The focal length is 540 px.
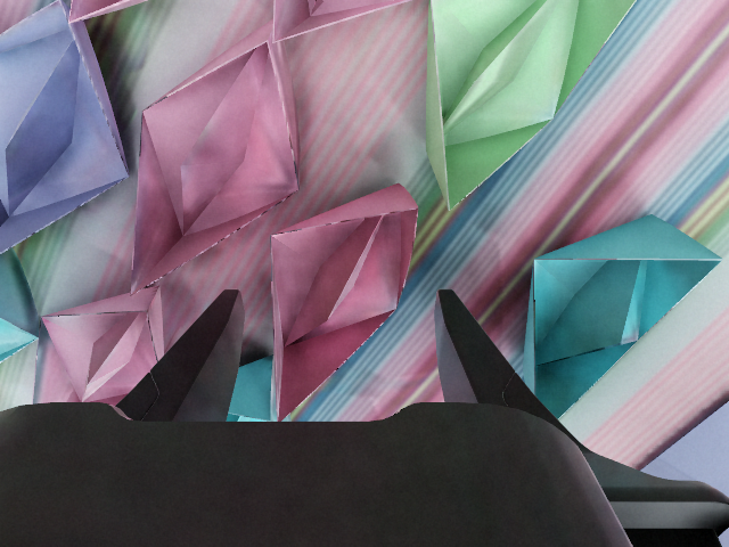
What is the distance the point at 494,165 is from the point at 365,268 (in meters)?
0.048

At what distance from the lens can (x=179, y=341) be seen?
125 mm

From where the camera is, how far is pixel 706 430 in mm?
189

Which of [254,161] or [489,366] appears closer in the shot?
[489,366]

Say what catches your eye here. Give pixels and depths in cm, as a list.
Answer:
- pink paper boat [332, 286]: 14.8 cm
- teal paper boat [574, 312]: 16.3 cm

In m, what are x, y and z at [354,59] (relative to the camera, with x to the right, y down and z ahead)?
(-0.002, -0.054, 0.138)

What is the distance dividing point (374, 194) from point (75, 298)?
96mm

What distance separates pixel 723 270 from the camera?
0.170 m

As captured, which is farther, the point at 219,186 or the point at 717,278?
the point at 717,278

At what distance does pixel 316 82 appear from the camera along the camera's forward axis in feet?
0.457

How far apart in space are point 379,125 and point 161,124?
5.7 centimetres

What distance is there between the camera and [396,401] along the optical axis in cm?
18.9

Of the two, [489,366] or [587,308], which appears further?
[587,308]

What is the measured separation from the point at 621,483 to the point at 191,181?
109 millimetres

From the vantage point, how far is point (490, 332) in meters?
0.177

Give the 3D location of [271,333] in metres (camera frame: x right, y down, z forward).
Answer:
(-0.030, 0.019, 0.174)

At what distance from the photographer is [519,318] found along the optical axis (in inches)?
6.89

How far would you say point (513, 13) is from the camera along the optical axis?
0.135 m
